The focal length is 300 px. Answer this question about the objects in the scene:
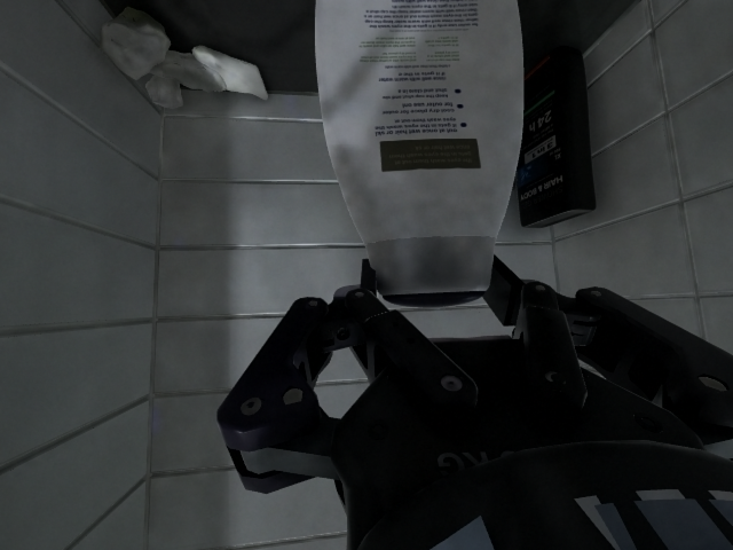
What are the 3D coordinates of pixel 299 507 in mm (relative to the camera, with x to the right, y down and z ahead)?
(-67, 233, 298)

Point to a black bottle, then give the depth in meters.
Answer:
(549, 109), 0.299 meters

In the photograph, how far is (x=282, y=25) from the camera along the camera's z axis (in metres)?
0.263

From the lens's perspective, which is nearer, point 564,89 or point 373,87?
point 373,87

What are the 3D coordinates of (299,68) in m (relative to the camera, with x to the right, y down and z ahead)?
(-0.070, -0.215, 0.309)

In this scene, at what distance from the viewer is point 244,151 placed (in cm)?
33.2

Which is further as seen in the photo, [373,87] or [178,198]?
[178,198]

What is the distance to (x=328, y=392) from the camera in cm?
31.4

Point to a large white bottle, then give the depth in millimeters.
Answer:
[426, 175], 137 millimeters

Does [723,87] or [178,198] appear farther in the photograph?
[178,198]

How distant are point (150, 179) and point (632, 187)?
0.462 metres

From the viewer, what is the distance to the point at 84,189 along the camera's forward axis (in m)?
0.221

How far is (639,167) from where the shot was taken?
0.858 ft

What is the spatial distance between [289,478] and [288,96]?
0.380 meters

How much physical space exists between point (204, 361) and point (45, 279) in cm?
14.7

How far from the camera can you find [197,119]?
330 mm

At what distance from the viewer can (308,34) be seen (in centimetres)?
27.2

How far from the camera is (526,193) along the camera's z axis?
1.072 ft

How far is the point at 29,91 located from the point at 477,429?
0.299 metres
